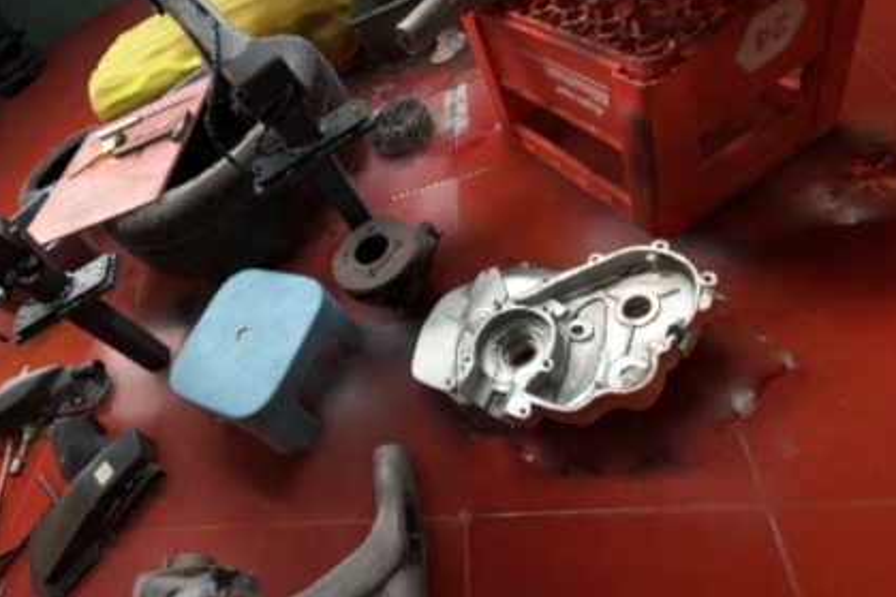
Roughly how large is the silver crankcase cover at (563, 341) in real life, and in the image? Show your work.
True span ≈ 35.8 cm
Edge pixels: (412, 367), (713, 317)
Apparent span = sqrt((713 - 412)^2 + (367 - 317)^2) = 305 px
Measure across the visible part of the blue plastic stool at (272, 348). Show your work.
True span ≈ 23.6 cm
Edge pixels: (235, 423), (307, 278)
Apparent span = sqrt((307 - 235)^2 + (423 - 278)^2) = 162 px
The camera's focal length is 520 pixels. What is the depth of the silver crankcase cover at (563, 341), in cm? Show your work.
Distance from the camera = focal length * true span / apparent span = 520 * 35.8 / 305 = 61.0 cm
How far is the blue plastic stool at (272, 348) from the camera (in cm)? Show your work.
Distance from the camera = focal length * true span / apparent span = 520 * 23.6 / 162 = 75.8 cm
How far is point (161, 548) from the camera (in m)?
0.798
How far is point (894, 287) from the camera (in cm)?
55.3
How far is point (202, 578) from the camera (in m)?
0.495
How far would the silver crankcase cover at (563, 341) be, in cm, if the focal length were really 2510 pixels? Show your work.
Distance from the camera = focal length * true span / apparent span = 2510 * 35.8 / 305 = 294.6 cm
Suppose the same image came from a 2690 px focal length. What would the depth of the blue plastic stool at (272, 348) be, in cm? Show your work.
Distance from the camera = focal length * true span / apparent span = 2690 * 23.6 / 162 = 391.9 cm
